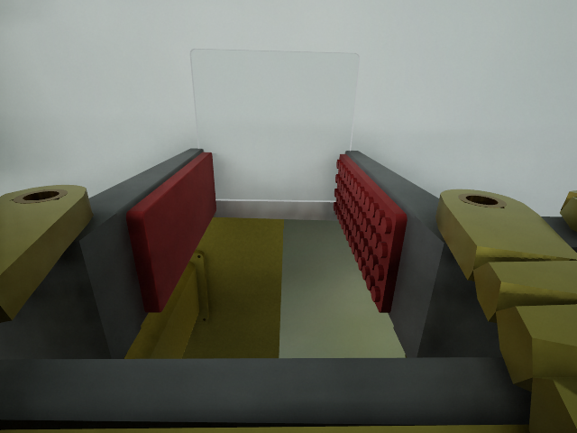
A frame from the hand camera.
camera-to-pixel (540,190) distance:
4.4 inches
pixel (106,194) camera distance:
2.3 inches
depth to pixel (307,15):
3.6 inches
